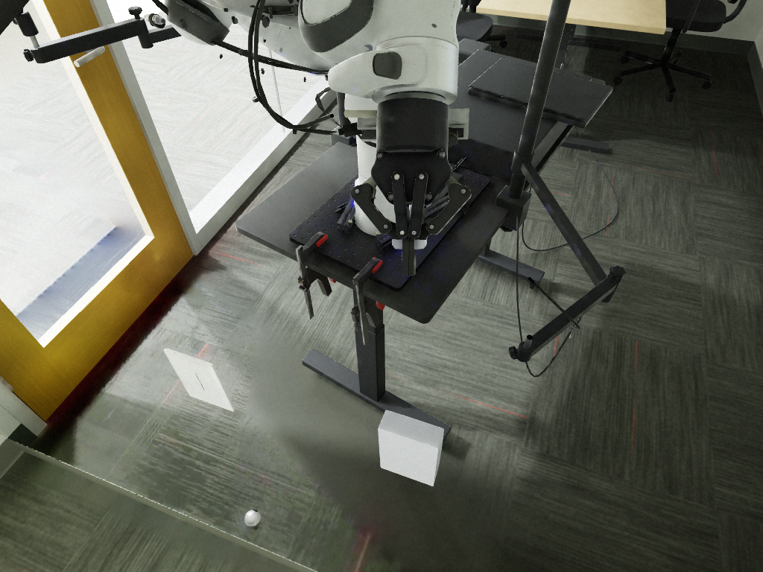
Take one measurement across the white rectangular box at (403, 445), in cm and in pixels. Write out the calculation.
True size: about 8.1 cm
Endpoints: (378, 437), (440, 458)
Size in pixels = sqrt((440 - 378)^2 + (458 - 437)^2) = 65 px
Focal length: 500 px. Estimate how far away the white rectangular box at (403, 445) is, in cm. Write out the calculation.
Distance from the camera = focal length * true size / size in pixels = 500 * 8.1 / 65 = 62.3 cm
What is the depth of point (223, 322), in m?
2.13
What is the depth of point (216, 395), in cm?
70.5
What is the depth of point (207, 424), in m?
1.81
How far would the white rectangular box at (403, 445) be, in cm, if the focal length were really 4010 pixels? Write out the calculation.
Distance from the camera = focal length * true size / size in pixels = 4010 * 8.1 / 65 = 499.7 cm
